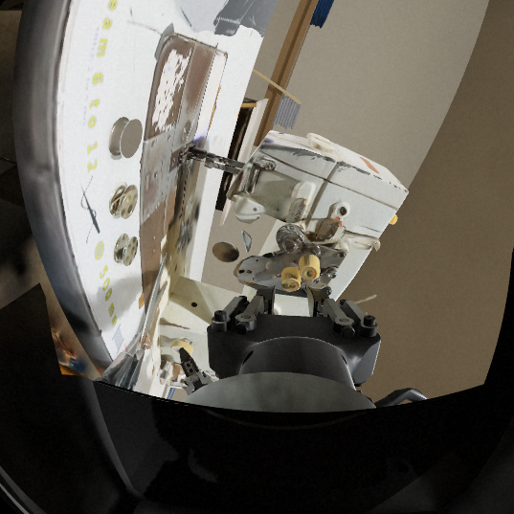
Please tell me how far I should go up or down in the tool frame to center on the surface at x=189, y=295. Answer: Move 2.6 in down.
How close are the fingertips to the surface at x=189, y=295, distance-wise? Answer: I estimate 9.5 in.
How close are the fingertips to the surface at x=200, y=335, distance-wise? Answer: I estimate 8.6 in.
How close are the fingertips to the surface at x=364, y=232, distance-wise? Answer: I estimate 4.0 in.
